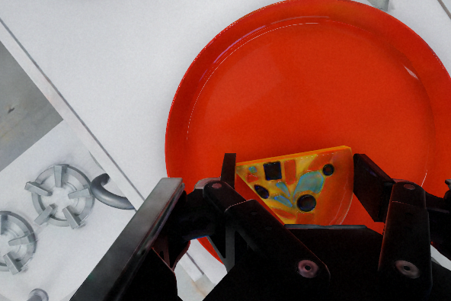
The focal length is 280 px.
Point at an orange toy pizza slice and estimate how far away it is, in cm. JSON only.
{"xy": [315, 193], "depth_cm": 15.8}
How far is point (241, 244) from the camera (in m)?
0.098
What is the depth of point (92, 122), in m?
0.194
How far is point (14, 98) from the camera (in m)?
1.029
